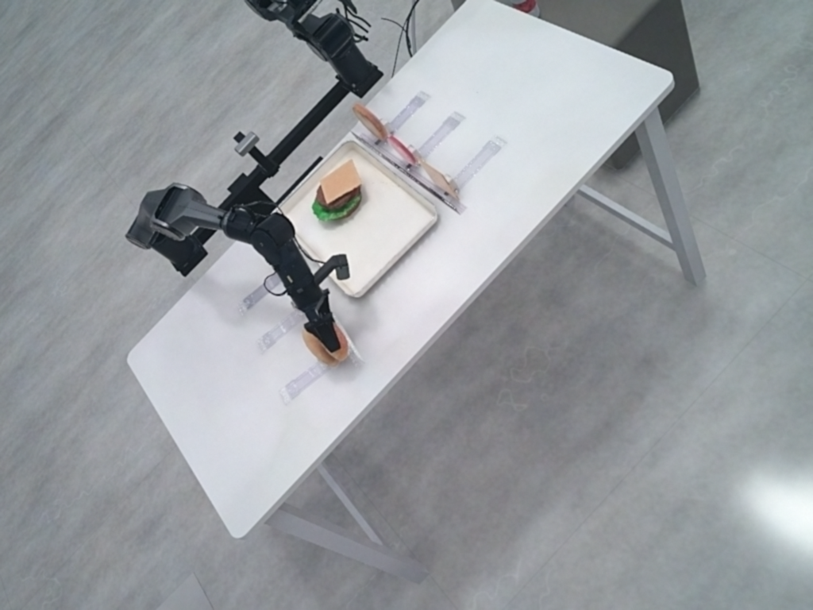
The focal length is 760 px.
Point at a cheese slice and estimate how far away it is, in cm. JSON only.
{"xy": [343, 176], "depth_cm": 163.4}
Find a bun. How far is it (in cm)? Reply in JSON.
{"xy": [364, 118], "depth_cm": 164.3}
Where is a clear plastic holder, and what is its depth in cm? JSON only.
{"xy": [420, 179], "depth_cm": 159.7}
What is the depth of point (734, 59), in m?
2.295
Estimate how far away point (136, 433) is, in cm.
272.3
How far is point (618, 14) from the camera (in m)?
2.001
